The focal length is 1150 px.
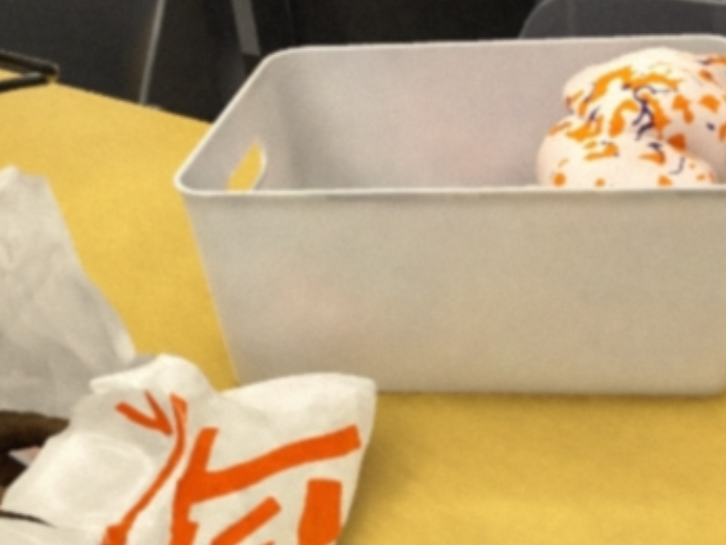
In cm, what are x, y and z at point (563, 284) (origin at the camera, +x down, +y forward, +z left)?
(0.7, 74.6, -13.1)

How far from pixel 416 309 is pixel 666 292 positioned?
16.7cm

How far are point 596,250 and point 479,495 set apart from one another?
0.568 ft

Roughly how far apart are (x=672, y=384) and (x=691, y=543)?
144mm

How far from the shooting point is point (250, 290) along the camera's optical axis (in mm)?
794

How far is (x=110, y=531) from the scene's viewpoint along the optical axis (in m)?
0.595

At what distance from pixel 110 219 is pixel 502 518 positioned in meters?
0.584

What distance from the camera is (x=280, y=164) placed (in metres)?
0.991

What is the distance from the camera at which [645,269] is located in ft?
2.390

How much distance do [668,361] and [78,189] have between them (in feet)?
2.223

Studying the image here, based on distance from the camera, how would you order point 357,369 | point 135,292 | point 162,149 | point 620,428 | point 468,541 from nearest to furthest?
1. point 468,541
2. point 620,428
3. point 357,369
4. point 135,292
5. point 162,149

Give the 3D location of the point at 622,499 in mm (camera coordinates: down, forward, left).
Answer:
(140, 694, -160)

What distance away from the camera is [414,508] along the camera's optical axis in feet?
2.333

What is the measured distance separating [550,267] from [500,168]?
29.0 cm

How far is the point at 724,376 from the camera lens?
76.6cm

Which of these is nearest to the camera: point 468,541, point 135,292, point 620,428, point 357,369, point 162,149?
point 468,541

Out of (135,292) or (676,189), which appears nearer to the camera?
(676,189)

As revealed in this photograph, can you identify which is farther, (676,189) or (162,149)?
(162,149)

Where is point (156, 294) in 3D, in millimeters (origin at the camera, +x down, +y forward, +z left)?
(19, 990, 174)

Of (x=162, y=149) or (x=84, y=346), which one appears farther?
(x=162, y=149)

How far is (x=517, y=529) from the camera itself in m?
0.683

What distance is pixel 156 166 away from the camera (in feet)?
4.050

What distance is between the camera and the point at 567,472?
723 mm
